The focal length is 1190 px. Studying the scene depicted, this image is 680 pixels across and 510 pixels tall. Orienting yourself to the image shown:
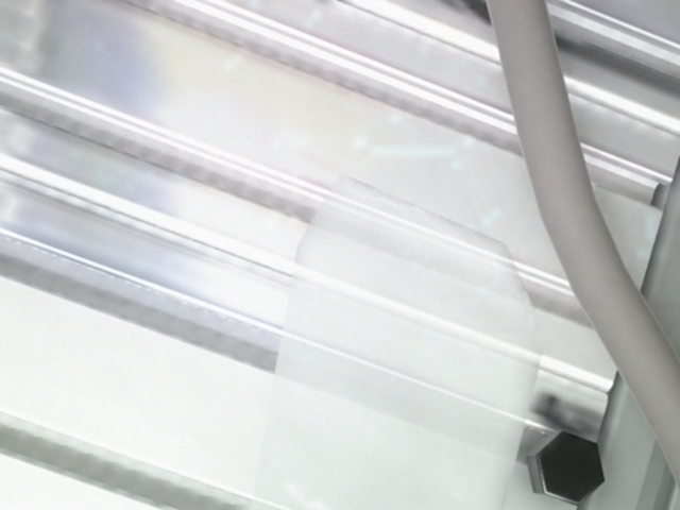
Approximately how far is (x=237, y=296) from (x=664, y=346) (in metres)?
0.114

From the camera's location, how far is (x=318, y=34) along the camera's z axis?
331 millimetres

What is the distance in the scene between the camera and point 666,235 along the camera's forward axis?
339 millimetres

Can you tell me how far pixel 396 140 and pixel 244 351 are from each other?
71 mm

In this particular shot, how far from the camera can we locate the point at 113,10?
1.059 ft

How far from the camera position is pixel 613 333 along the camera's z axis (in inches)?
12.38

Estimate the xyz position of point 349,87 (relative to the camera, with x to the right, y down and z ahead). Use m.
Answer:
(0.003, -0.046, 0.330)

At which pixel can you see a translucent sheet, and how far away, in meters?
(401, 303), 0.313 meters

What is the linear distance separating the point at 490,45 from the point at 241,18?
71 millimetres

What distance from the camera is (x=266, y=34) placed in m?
0.341

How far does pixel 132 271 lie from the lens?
1.023ft

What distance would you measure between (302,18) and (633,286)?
116 mm

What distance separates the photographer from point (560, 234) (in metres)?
0.316

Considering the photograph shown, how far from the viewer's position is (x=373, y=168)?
327 millimetres

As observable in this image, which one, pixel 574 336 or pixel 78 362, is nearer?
pixel 78 362

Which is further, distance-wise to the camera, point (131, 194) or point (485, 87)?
point (485, 87)

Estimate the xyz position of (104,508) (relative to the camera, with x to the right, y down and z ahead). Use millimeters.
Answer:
(-59, 64, 301)

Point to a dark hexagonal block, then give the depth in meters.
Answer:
[563, 475], 0.311 meters
